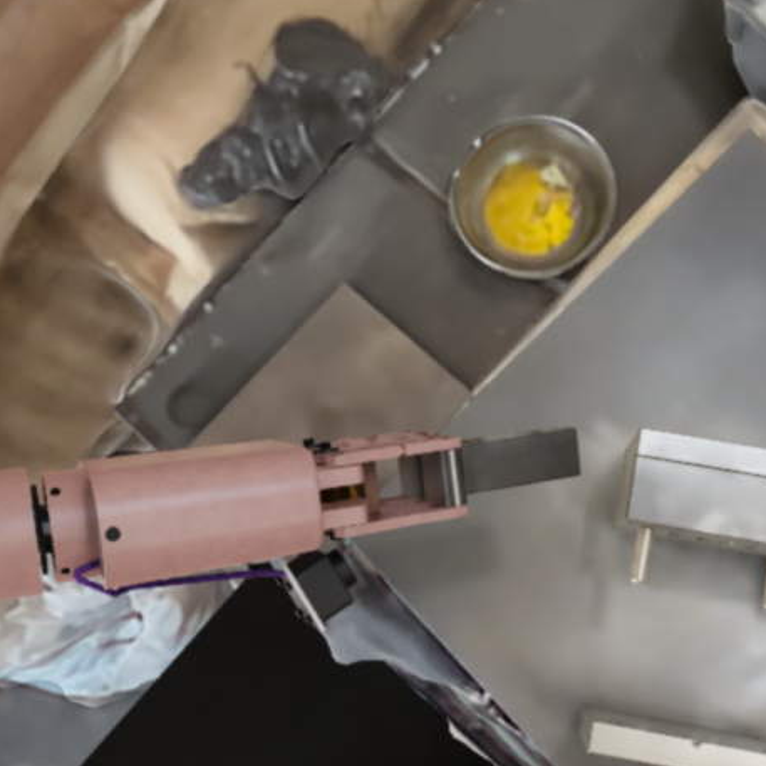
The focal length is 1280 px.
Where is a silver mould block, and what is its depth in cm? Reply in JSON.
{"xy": [689, 481], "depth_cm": 59.8}
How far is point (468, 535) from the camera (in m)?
0.693
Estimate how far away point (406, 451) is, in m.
0.494
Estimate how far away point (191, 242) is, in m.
0.858
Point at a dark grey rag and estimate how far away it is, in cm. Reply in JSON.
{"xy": [324, 89], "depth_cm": 78.4}
